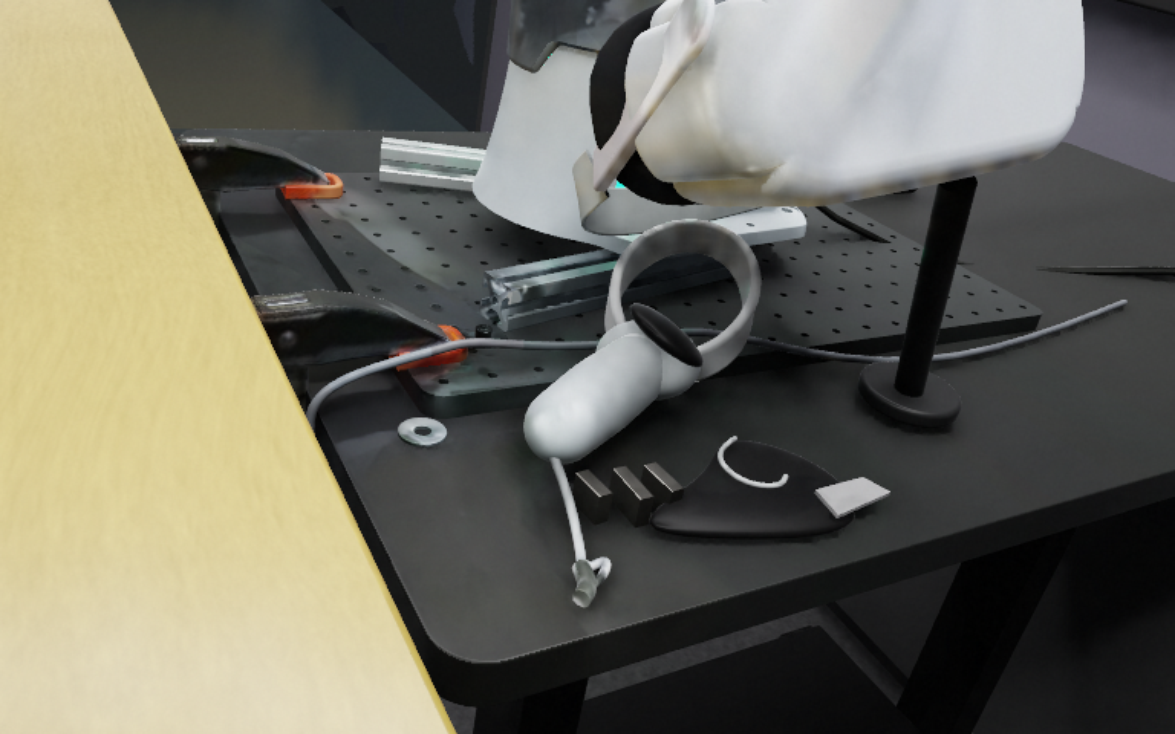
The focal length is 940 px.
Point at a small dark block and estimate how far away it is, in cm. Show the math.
Position in the image: (586, 487)
Edge pixels: (625, 466), (631, 522)
Apparent span = sqrt((631 - 625)^2 + (522 - 466)^2) = 56 px
Real span: about 2.4 cm
Distance = focal length * real span / apparent span = 940 * 2.4 / 56 = 40.3 cm
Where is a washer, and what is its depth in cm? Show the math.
Position in the image: (410, 427)
Edge pixels: (397, 432), (446, 432)
Apparent span = 446 - 397 = 49 px
Real span: about 2.2 cm
Distance = focal length * real span / apparent span = 940 * 2.2 / 49 = 42.2 cm
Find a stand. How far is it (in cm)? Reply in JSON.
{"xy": [909, 381], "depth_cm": 49.9}
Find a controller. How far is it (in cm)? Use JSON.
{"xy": [569, 435], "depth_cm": 38.6}
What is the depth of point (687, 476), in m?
0.433
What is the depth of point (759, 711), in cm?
126.3
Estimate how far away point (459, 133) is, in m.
0.856
